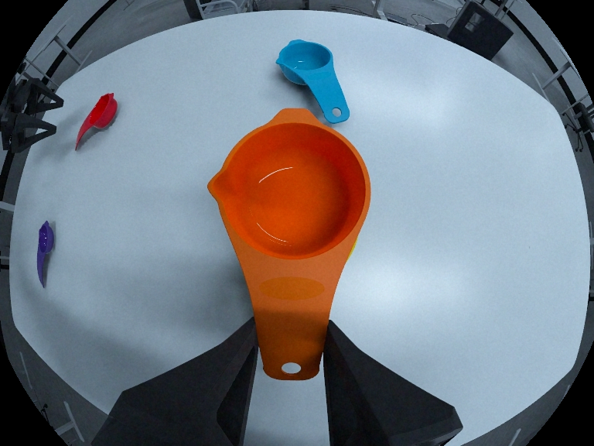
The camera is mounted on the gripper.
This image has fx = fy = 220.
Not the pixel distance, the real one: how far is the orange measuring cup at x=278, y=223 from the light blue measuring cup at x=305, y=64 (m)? approximately 0.245 meters
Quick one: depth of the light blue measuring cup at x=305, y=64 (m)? approximately 0.245 meters
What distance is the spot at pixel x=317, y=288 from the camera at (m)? approximately 0.091 meters
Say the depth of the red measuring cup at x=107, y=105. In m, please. approximately 0.214 meters
